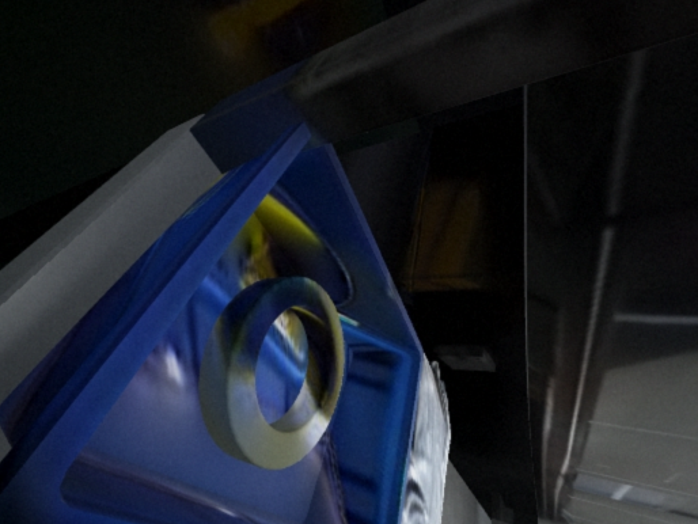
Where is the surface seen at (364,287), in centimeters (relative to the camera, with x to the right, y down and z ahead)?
(1.1, 2.0, 24.3)

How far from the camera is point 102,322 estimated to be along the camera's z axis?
10.3 cm

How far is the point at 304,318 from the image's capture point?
23.8cm

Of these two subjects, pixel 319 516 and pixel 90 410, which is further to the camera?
pixel 319 516

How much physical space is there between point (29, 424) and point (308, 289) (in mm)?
153

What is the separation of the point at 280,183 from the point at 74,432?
15.1cm

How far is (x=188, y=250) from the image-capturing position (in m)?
0.092

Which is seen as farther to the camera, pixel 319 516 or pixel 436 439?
pixel 436 439

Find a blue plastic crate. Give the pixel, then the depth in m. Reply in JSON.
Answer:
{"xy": [69, 496], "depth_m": 0.065}

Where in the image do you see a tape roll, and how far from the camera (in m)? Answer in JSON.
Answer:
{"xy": [255, 445], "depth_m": 0.162}

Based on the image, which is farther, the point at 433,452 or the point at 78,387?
the point at 433,452

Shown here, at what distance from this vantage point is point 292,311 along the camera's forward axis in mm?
235

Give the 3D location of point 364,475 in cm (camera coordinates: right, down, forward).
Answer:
(1.1, 16.8, 24.5)

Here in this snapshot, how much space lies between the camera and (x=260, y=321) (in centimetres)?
17.1

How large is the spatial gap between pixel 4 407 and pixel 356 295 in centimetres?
19.9

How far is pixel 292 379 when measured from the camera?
0.231 metres

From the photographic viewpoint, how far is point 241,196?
108 mm

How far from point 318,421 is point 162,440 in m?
0.104

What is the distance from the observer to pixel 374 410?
0.278 meters
